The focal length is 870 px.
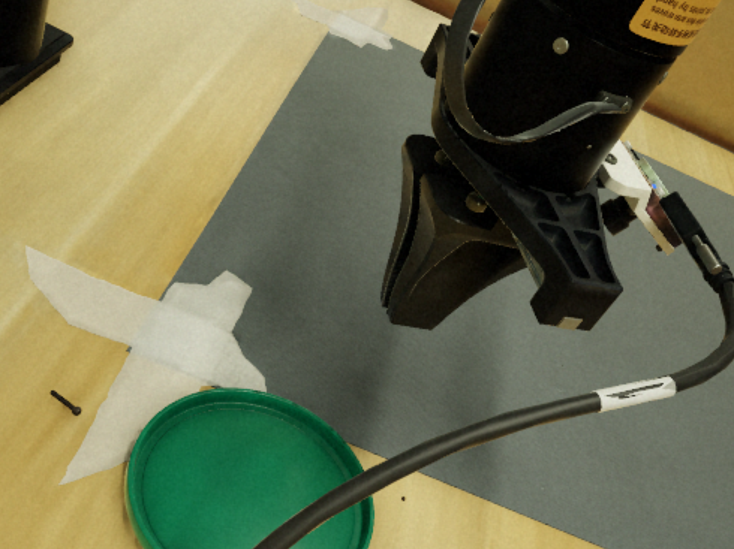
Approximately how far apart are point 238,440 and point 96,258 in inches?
4.23

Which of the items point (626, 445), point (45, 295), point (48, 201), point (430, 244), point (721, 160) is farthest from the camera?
point (721, 160)

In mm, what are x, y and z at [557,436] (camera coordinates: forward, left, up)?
(396, -87, -74)

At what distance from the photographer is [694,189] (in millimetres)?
668

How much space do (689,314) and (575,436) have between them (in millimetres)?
164

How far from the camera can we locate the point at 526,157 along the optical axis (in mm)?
275

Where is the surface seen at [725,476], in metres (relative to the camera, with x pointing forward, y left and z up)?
(0.421, -0.173, -0.098)

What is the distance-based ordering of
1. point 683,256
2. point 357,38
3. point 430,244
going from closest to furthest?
point 430,244 < point 683,256 < point 357,38

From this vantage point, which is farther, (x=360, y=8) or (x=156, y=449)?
(x=360, y=8)

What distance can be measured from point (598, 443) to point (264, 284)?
17.0cm

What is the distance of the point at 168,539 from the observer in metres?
0.283

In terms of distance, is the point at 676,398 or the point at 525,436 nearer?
the point at 525,436

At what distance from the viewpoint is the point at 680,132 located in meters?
0.751

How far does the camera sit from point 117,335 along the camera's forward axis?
0.342 metres

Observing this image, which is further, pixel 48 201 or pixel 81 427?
pixel 48 201

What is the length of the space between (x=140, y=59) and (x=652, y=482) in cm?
35.6

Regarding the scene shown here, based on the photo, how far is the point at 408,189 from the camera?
321 millimetres

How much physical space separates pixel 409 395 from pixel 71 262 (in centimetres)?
15.3

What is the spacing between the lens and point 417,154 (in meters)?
0.313

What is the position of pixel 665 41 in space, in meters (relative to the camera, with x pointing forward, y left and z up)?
(0.250, -0.086, 0.067)

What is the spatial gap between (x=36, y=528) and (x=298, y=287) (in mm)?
167

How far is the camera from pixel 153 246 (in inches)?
15.30

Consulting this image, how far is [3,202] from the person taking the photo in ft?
1.224
